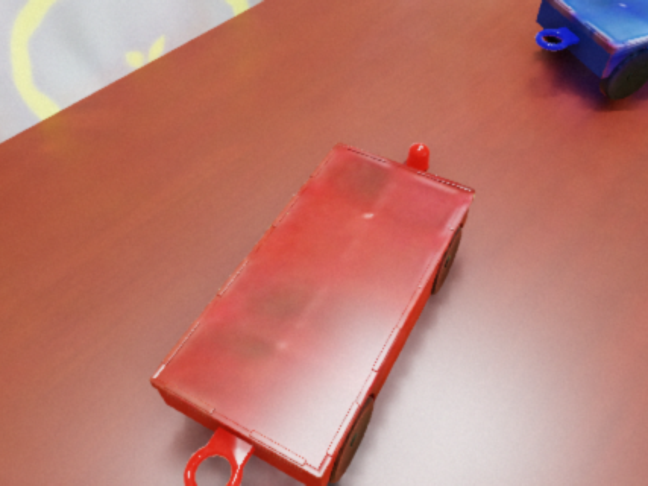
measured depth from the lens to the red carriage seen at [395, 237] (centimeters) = 25
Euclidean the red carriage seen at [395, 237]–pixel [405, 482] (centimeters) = 10
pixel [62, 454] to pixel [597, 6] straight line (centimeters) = 39
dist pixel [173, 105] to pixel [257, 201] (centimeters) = 11
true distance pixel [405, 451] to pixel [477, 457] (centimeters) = 3
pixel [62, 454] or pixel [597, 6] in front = pixel [62, 454]
